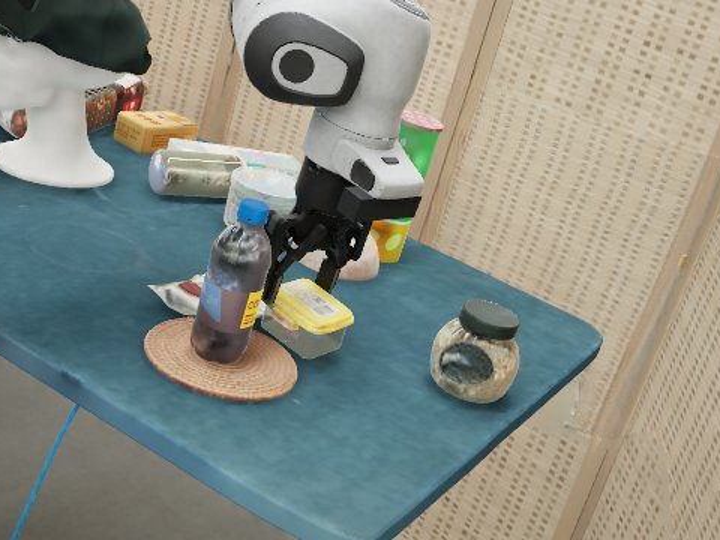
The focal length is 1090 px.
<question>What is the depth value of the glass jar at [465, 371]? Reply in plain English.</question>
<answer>Measured from the camera, the glass jar at [465, 371] is 1.14 m away.</answer>
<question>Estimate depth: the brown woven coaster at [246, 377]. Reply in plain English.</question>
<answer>The distance between the camera and the brown woven coaster at [246, 377] comes out to 1.07 m.</answer>
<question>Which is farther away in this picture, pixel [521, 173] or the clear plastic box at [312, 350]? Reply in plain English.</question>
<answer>Comparing how far pixel [521, 173] and the clear plastic box at [312, 350] are from the camera, the farther is pixel [521, 173].</answer>
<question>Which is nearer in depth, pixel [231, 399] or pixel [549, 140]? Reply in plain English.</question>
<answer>Pixel [231, 399] and pixel [549, 140] differ in depth, and the closer of them is pixel [231, 399].</answer>
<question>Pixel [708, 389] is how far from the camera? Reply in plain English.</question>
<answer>The depth of pixel [708, 389] is 1.48 m.</answer>
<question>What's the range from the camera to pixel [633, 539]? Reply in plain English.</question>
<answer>The z-distance from the camera to pixel [633, 539] is 1.59 m.</answer>
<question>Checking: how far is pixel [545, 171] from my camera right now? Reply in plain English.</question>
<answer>In this image, the depth of pixel [545, 171] is roughly 1.72 m.</answer>
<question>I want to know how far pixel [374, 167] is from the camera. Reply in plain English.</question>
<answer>The distance between the camera and pixel [374, 167] comes out to 1.04 m.</answer>
